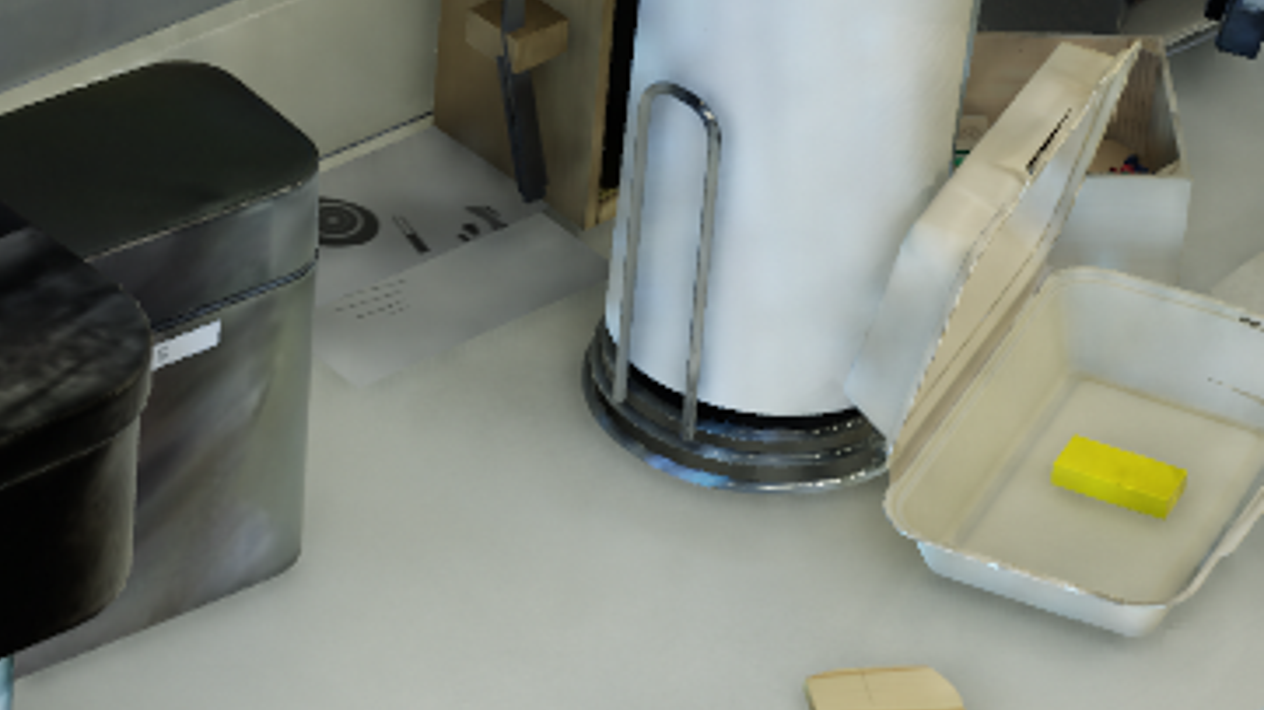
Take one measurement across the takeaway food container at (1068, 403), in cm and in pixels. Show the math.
True size ≈ 22.3 cm
Edges: (963, 164), (1162, 615)
Size in pixels = √((1162 − 963)² + (615 − 164)²) = 493 px
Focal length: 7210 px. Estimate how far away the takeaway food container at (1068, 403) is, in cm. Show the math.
Depth = focal length × true size / size in pixels = 7210 × 22.3 / 493 = 326.1 cm
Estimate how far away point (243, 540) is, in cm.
327.2
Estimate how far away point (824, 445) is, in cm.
340.1
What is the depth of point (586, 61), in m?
3.491
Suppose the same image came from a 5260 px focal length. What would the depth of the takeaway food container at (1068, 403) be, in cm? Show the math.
Depth = focal length × true size / size in pixels = 5260 × 22.3 / 493 = 237.9 cm
